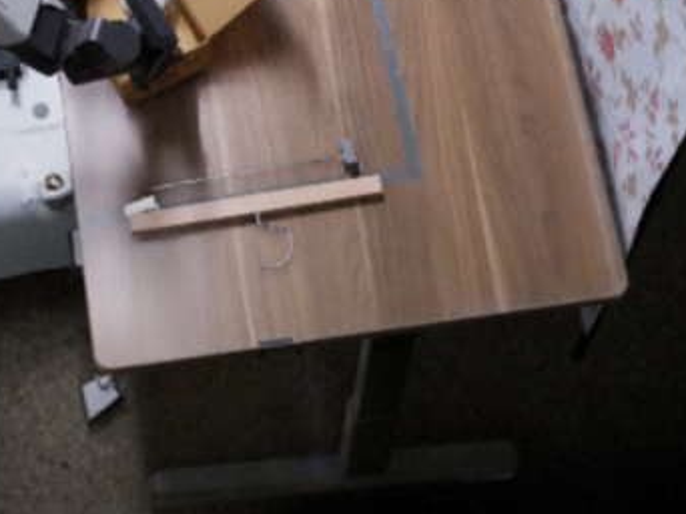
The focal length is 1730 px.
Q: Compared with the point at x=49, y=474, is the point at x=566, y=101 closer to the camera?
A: Yes.
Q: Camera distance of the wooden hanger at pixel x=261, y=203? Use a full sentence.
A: Measured from the camera, the wooden hanger at pixel x=261, y=203 is 2.39 m away.
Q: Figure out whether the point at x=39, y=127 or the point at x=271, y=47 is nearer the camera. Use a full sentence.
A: In the depth comparison of the point at x=271, y=47 and the point at x=39, y=127, the closer one is the point at x=271, y=47.
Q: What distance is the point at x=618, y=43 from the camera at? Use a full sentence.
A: By my estimate, the point at x=618, y=43 is 2.39 m from the camera.
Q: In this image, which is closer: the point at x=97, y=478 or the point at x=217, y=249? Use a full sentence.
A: When the point at x=97, y=478 and the point at x=217, y=249 are compared by distance to the camera, the closer is the point at x=217, y=249.
